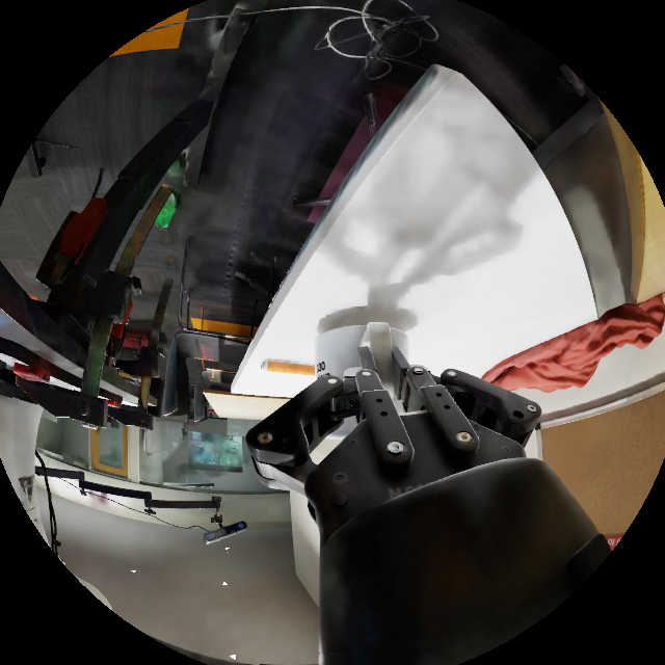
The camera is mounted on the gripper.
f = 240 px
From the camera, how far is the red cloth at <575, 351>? 270 millimetres, roughly.
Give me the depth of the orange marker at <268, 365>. 334 millimetres, roughly.
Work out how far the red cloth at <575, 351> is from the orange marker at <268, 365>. It comes to 509 millimetres.
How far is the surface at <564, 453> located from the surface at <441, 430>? The distance is about 783 millimetres.
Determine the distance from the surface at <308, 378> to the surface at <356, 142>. It comes to 746 millimetres.
